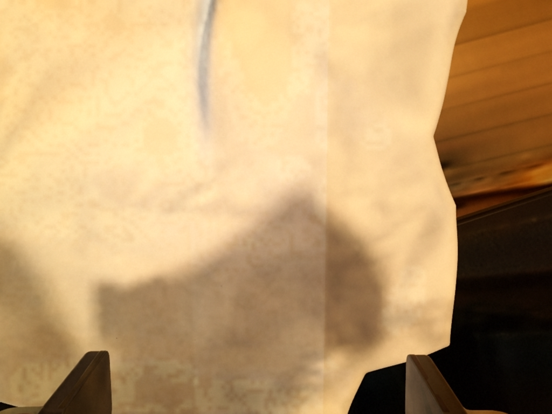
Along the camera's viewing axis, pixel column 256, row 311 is 31.8 centimeters out.
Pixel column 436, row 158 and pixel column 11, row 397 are 30.4 centimeters apart.
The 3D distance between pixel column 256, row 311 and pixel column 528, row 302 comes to 43.0 centimeters.
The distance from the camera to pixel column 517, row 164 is 102.6 centimeters.
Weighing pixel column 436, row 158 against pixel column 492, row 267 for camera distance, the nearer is pixel column 436, row 158.
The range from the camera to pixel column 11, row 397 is 34.6 centimeters.
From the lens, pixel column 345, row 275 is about 30.9 centimeters away.
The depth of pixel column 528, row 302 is 62.0 centimeters.
